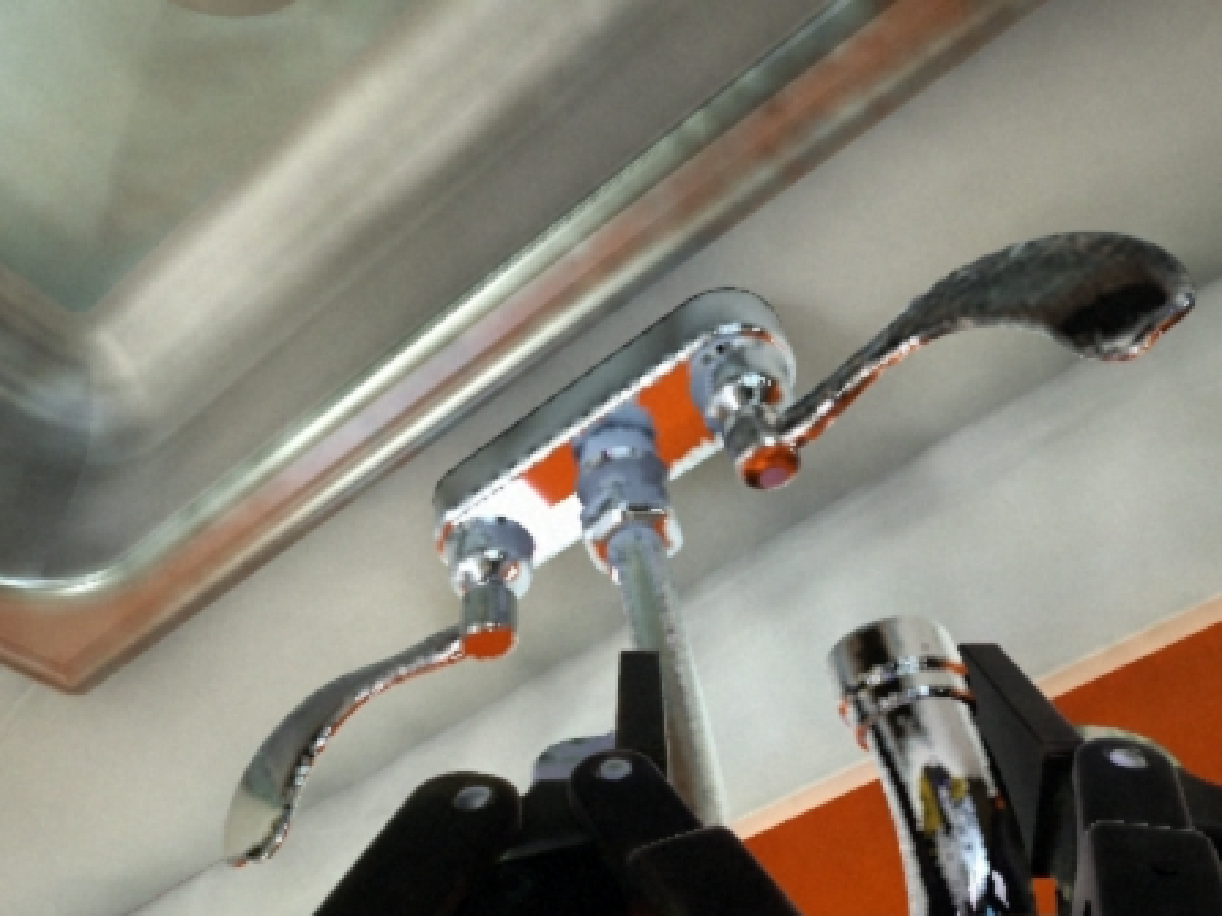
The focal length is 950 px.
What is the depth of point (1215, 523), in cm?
27.4
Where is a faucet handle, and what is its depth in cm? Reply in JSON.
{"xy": [288, 747], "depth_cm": 30.5}
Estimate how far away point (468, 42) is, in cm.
33.1
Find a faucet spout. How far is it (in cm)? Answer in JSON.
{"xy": [925, 717], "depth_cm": 13.5}
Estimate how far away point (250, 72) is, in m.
0.33
